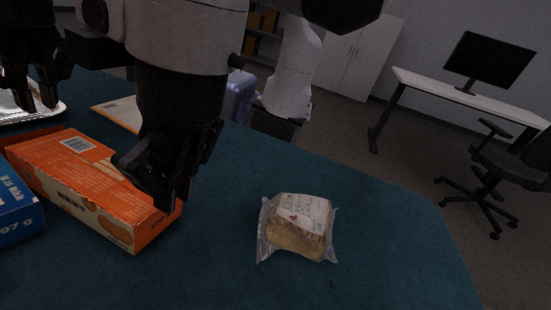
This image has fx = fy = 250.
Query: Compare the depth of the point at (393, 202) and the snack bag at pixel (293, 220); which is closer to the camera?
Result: The snack bag at pixel (293, 220).
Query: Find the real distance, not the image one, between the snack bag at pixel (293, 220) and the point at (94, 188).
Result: 260 mm.
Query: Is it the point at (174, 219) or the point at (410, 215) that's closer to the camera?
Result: The point at (174, 219).
